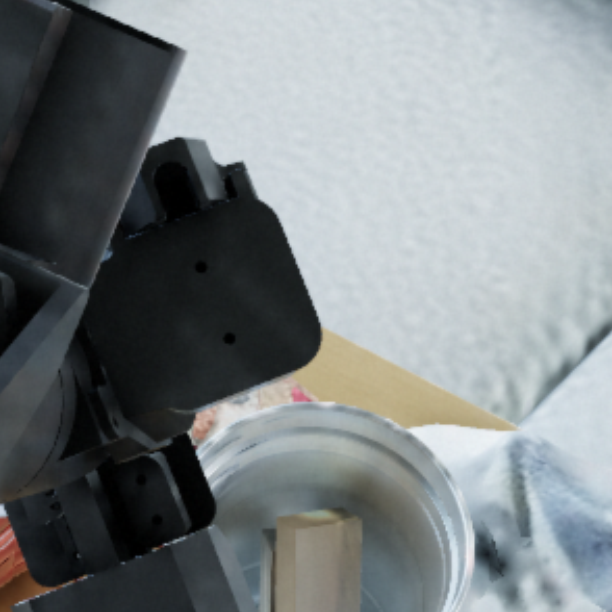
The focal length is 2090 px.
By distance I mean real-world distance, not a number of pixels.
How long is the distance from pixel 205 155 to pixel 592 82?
108.9 cm

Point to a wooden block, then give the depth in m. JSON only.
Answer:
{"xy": [307, 594], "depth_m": 0.681}

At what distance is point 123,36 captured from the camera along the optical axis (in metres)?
0.460

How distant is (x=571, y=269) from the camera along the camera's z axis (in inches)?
59.32

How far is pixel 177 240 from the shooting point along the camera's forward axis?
544 mm

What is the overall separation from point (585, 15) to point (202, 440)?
36.21 inches

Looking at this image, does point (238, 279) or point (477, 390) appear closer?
point (238, 279)

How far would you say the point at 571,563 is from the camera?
71.2 centimetres

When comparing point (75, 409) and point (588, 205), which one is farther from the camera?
point (588, 205)

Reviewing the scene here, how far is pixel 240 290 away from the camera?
0.544 meters

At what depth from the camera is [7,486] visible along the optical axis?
0.497m

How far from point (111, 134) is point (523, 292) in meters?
1.045

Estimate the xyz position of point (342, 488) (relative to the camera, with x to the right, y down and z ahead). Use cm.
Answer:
(1.2, 6.1, 69.7)

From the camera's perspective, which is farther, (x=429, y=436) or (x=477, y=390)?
(x=477, y=390)

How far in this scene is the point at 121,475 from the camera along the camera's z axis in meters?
0.582

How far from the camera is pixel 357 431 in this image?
678 mm

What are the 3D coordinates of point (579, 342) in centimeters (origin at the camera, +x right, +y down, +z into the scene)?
(19.6, 2.6, 149.5)

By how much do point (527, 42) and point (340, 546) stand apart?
990mm
